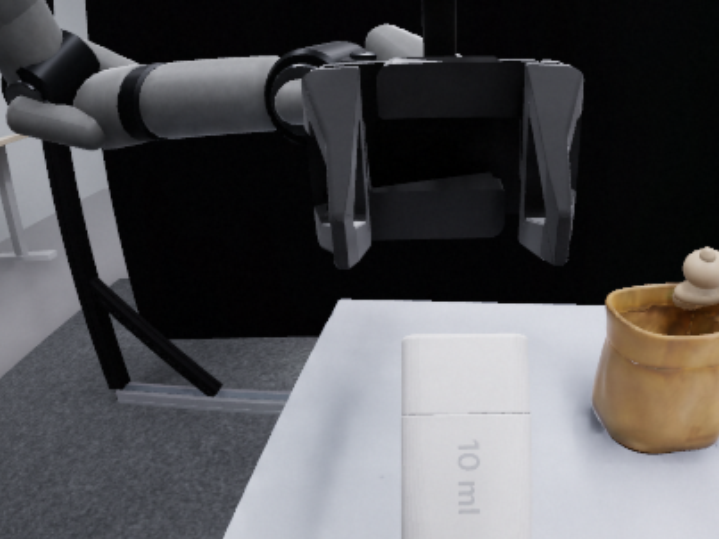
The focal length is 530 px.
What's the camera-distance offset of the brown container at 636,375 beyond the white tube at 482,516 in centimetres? 17.1 cm.
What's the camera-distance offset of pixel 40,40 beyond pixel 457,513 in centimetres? 30.3 cm.
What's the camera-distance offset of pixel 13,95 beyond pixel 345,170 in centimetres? 26.1 cm.
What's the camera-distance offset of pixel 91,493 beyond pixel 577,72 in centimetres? 91.0 cm.
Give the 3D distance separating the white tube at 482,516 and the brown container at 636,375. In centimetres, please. 21.1 cm.
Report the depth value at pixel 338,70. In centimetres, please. 17.3 cm.
